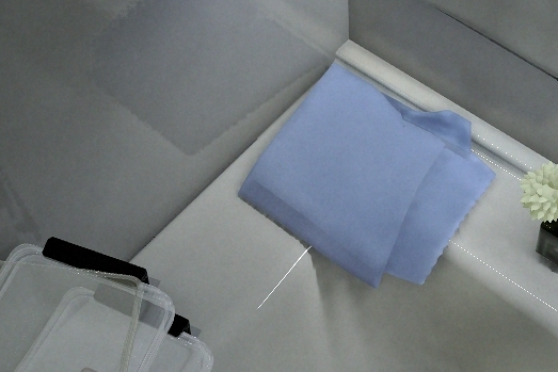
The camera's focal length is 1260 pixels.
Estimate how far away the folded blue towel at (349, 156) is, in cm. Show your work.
Physical size ≈ 17.0 cm
Endpoints: (290, 116), (456, 229)
Apparent size = √((456 - 290)² + (229 - 116)²) = 201 px
Depth = focal length · physical size / apparent size = 1260 · 17.0 / 201 = 106.6 cm
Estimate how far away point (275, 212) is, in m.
1.024
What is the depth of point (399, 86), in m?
1.072
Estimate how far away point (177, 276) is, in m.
1.009
